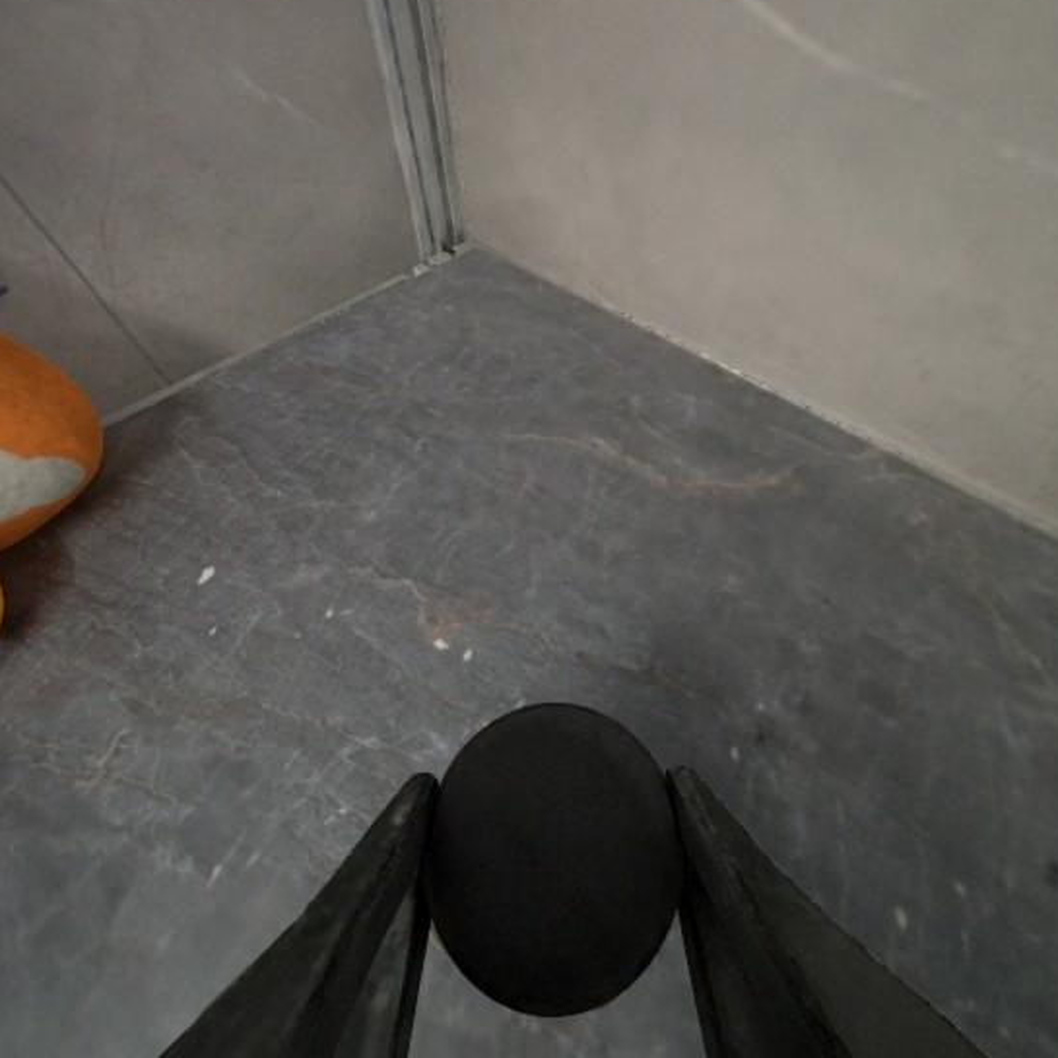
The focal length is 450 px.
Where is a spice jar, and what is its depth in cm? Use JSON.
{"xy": [542, 839], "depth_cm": 7.9}
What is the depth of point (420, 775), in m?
0.089
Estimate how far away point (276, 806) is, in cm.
17.9
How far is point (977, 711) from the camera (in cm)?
20.2
